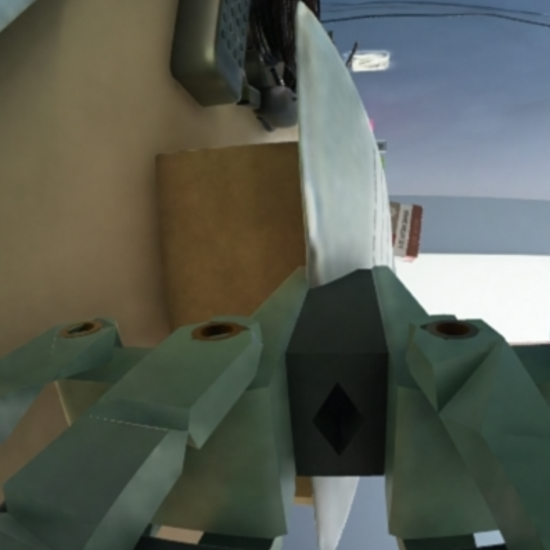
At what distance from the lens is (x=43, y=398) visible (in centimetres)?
9.6

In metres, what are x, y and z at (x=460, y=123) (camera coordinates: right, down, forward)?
(0.529, -0.453, 1.070)

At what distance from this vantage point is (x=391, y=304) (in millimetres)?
68

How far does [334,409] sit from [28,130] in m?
0.099

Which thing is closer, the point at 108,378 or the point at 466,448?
the point at 466,448

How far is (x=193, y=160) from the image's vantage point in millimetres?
154

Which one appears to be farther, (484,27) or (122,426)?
(484,27)

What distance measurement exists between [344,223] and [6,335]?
0.085m

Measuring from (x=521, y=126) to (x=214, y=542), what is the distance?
51.19 inches

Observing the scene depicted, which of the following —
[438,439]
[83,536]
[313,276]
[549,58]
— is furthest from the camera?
[549,58]

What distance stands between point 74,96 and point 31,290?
0.057m

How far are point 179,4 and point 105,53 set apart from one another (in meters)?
0.064

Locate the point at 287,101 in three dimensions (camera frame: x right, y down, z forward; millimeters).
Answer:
(6, -122, 275)

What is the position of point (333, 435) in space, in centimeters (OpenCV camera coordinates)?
(0.8, 2.4, 5.9)

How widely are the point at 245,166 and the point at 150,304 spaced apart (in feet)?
0.208

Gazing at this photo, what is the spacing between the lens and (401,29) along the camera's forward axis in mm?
616

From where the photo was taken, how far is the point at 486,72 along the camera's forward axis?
2.385 feet

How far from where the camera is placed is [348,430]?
0.194 ft

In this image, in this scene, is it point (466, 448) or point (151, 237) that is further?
point (151, 237)

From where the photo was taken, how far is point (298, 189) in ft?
0.484

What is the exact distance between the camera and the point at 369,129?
10.0 centimetres

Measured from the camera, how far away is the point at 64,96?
102 millimetres

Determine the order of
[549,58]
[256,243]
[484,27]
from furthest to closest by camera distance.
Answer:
[549,58] → [484,27] → [256,243]
